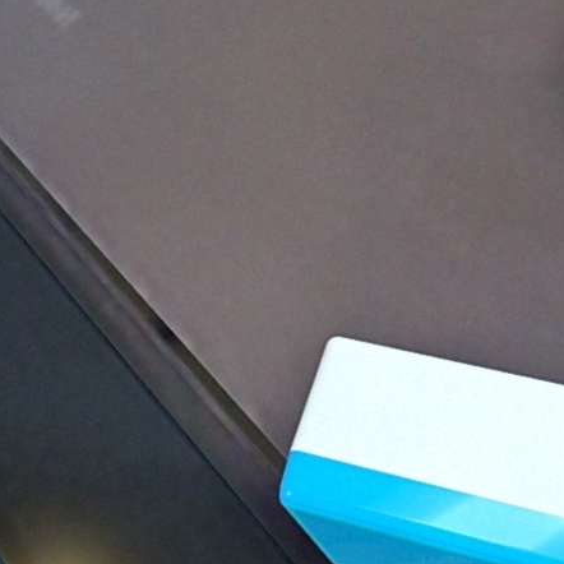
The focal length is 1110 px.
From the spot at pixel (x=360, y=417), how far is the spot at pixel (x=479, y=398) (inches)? They're about 0.7 inches apart.
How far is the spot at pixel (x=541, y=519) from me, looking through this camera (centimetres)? 14.4 centimetres.
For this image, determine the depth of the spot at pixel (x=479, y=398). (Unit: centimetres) Somewhere near 15.3 centimetres.
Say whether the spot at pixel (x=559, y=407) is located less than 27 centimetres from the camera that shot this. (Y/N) Y
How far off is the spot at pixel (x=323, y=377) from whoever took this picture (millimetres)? I'd estimate 161 millimetres.
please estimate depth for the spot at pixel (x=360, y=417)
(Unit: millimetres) 157 millimetres, roughly.
